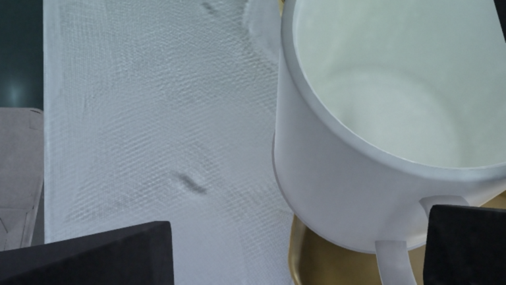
Input: If the jaws kept going straight ahead, would they pass within 2 centimeters of point (362, 25)? Return a boolean.
Output: False
Input: Point (330, 88) — how far ahead of the fingertips along the approach axis? Round it. Tell me briefly.
Output: 14 centimeters along the approach axis.
Input: sideways + vertical offset from gripper axis to point (330, 88)
Round it. Answer in a sentence.
Output: You'd go 3 centimeters to the right and 0 centimeters up.
Input: Estimate the gripper-frame move that brings the fingertips to point (437, 46). Round it. Reply in plain English.
Output: 6 centimeters to the right, 2 centimeters up and 12 centimeters forward in the hand's frame.
